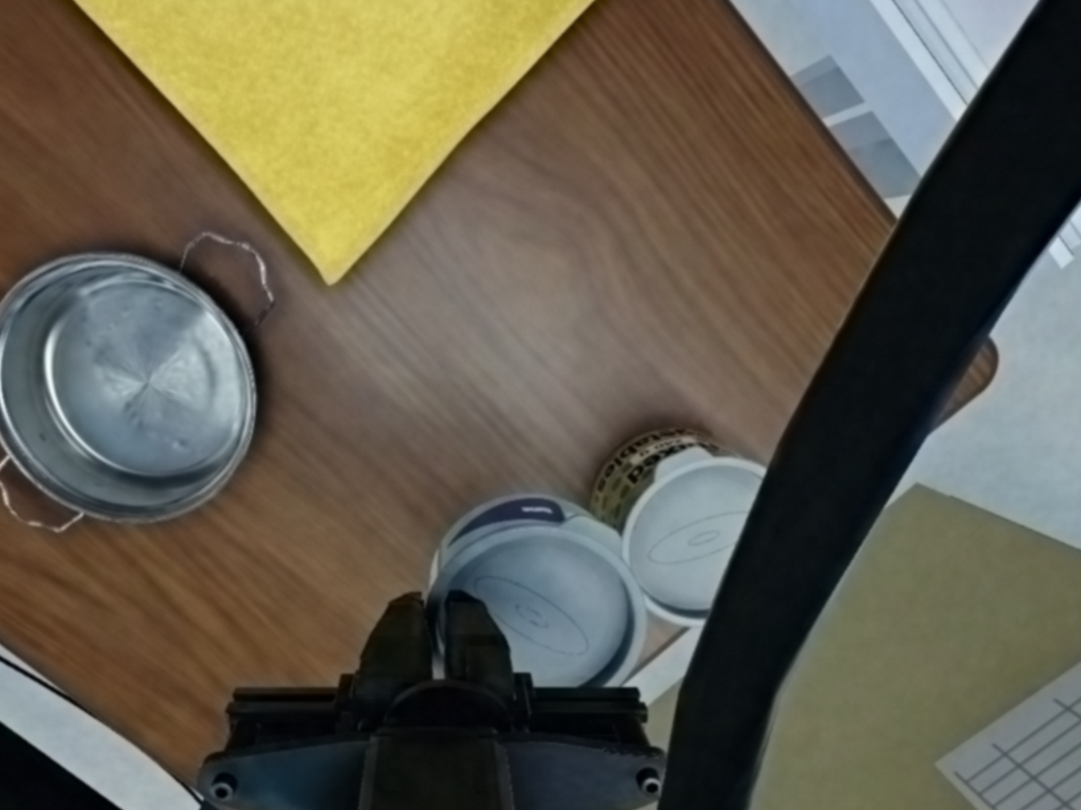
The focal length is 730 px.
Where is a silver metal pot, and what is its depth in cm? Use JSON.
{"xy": [139, 414], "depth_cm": 29.6}
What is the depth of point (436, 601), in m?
0.211
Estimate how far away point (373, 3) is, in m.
0.249
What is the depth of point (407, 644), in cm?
18.1
